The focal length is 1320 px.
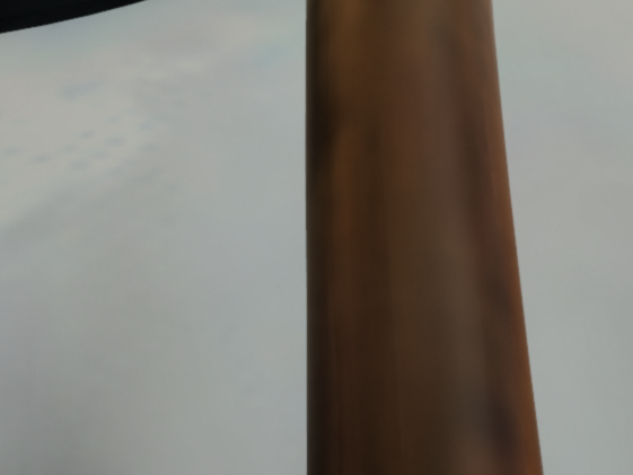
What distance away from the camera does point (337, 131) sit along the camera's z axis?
0.085 m

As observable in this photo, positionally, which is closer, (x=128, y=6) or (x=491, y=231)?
(x=491, y=231)

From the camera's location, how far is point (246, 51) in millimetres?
229

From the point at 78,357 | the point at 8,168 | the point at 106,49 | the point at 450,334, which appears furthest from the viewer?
the point at 106,49

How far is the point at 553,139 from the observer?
0.682ft

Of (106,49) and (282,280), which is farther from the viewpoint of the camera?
(106,49)

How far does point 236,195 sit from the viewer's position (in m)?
0.199

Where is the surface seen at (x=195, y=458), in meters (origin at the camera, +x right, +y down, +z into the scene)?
(-0.015, 0.027, 0.160)

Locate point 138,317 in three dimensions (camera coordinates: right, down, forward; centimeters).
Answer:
(-2.4, 1.1, 18.0)

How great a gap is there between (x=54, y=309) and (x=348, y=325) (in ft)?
0.366

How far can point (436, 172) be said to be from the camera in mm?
81

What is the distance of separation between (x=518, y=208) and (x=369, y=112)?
114mm

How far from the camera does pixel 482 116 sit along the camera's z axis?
0.086m

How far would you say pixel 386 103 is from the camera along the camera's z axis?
0.278 ft

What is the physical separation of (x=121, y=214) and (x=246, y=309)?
0.028 m

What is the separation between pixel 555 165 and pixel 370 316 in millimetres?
133

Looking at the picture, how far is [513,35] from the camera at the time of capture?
23.1cm

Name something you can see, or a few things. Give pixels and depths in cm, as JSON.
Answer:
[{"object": "wooden spoon", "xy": [396, 155], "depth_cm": 8.2}]
